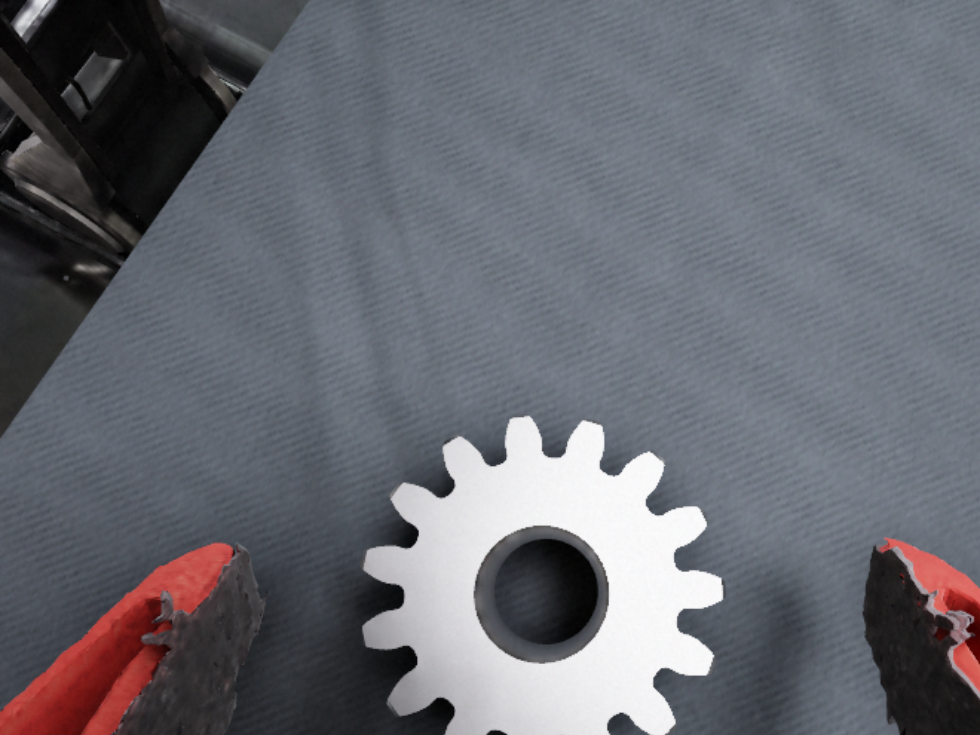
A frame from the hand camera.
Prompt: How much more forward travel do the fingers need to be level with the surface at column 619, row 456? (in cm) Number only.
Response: 2.5

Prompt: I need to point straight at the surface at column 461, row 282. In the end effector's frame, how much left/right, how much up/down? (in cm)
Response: 1.6 left and 1.8 up

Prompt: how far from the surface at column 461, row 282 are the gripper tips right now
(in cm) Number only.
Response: 4.9

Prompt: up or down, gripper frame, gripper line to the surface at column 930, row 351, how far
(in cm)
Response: 1.0 up

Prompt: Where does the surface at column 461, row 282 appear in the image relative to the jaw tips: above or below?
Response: above

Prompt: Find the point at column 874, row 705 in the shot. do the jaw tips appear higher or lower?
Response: higher

